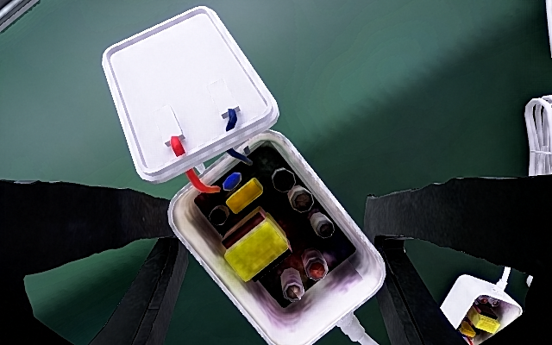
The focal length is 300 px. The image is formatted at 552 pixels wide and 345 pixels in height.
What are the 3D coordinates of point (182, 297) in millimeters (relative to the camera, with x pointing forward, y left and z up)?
(243, 75, -101)

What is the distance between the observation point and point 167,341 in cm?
25.1

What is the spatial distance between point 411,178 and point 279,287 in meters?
0.161

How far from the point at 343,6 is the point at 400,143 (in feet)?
0.327

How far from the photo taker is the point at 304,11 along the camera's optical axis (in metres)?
0.200

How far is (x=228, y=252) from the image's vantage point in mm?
76

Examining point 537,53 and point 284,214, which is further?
point 537,53

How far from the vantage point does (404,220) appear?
6.3cm

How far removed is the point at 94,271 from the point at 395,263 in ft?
0.812

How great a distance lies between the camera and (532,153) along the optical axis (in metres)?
0.207

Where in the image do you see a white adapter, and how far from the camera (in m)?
(268, 223), 0.076 m

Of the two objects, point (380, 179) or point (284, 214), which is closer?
point (284, 214)

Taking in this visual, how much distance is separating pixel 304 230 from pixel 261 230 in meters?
0.020

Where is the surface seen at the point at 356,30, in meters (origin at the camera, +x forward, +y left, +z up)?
(0.201, -0.053, 0.094)

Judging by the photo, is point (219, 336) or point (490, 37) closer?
point (490, 37)

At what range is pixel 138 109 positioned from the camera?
6.8cm

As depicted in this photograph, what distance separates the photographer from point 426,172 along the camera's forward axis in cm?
21.6

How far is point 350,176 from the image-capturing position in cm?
21.9
